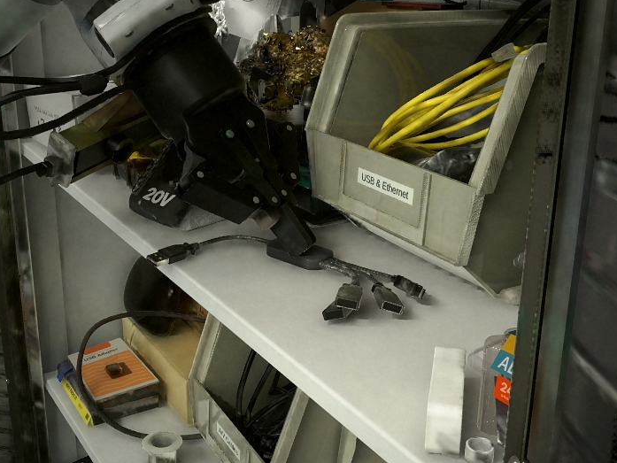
Prompt: how far away is the small white box near x=450, y=414 from the camera in this shot
Response: 397 millimeters

Prompt: how far away is the yellow cable near x=403, y=121 from the camera in this shot
Response: 599 millimeters

Prompt: how far away is the point at x=469, y=451 from the camera in this shot
Response: 399 millimeters

Prompt: how far away is the empty spool near x=158, y=461 from the camera in this shot
Response: 906 millimeters

Prompt: how far away is the point at x=505, y=182 from the camera in this shot
Response: 551 millimeters

Prompt: how far away is the point at x=448, y=360 from the camera in this shot
Response: 442 millimeters

Prompt: Range to the point at x=76, y=456?
Response: 1183 millimeters

Prompt: Which is at a greater distance from the camera, the point at x=564, y=89 or the point at x=6, y=428?
Response: the point at x=6, y=428

